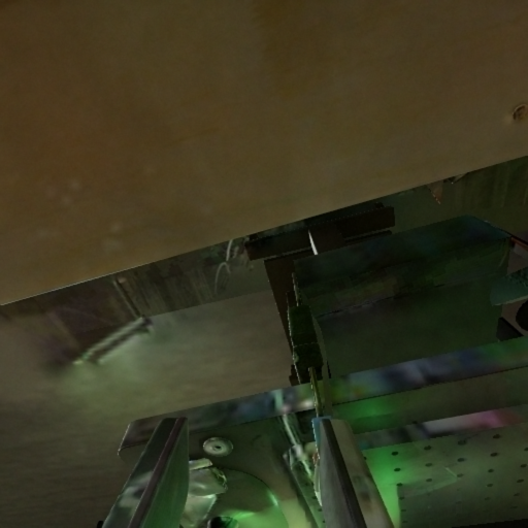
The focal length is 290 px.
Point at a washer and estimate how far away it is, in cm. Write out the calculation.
Position in the image: (217, 441)
Endpoints: (203, 447), (232, 447)
Size in pixels = 232 - 203 = 29 px
True size ~ 2.5 cm
Distance from the camera = focal length * true size / size in pixels = 290 * 2.5 / 29 = 25.0 cm
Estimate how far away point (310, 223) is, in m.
1.101
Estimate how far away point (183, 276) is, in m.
1.211
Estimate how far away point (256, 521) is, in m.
0.309
